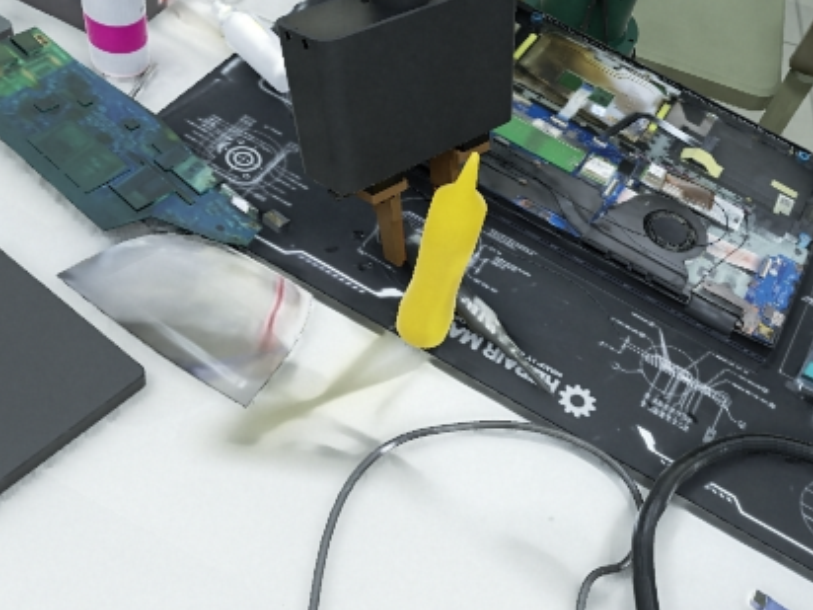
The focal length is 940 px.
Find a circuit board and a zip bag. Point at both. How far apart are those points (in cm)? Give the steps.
Circuit board: at (70, 113), depth ≈ 60.4 cm
Zip bag: at (233, 354), depth ≈ 55.8 cm
Gap across the image ≈ 19.6 cm
Depth gap = 60.4 - 55.8 = 4.6 cm
Distance = √(gap across the image² + depth gap²) = √(19.6² + 4.6²) = 20.1 cm
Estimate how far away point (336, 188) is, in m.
0.532
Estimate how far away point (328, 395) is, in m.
0.566
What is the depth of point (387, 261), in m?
0.629
